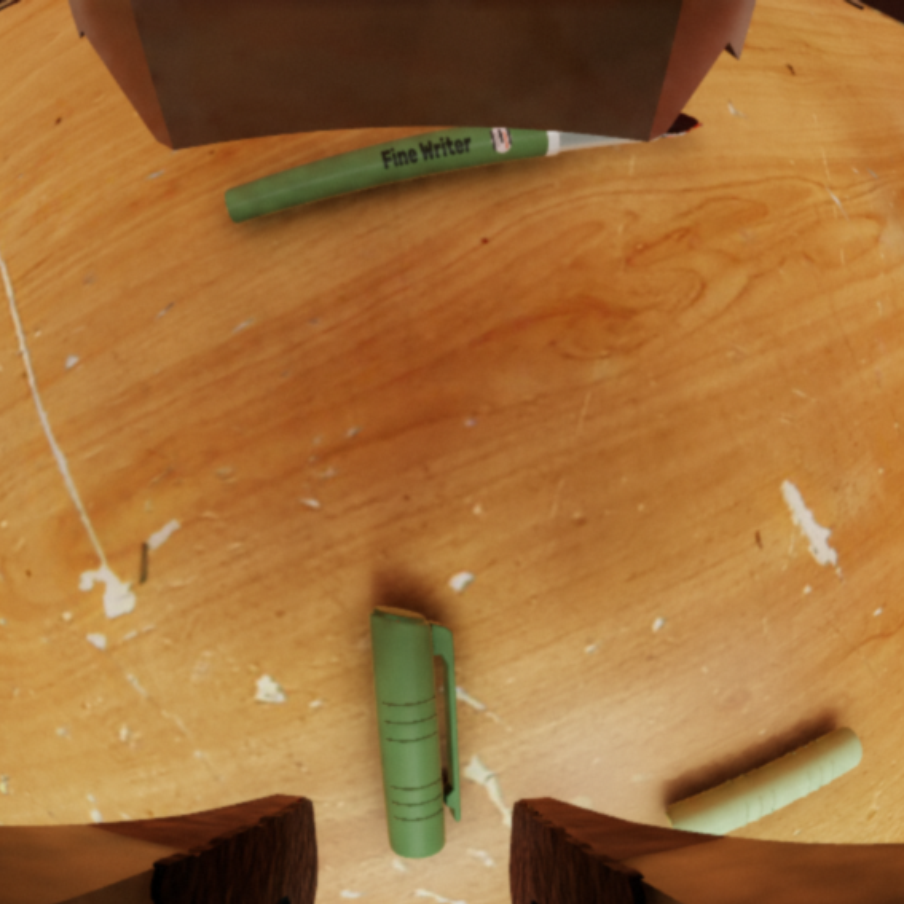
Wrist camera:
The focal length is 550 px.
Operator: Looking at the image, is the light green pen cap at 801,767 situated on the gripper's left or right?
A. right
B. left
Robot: A
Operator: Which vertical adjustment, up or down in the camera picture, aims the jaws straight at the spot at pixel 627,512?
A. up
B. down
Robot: A
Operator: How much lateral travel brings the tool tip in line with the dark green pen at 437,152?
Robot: Right: 0.2 inches
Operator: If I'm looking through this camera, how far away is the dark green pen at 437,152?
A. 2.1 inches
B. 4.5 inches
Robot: B
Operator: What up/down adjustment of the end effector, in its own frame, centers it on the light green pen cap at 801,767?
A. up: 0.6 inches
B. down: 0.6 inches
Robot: B
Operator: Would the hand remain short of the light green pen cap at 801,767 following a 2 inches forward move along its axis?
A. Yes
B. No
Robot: B
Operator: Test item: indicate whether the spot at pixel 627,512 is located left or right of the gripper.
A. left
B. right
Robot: B
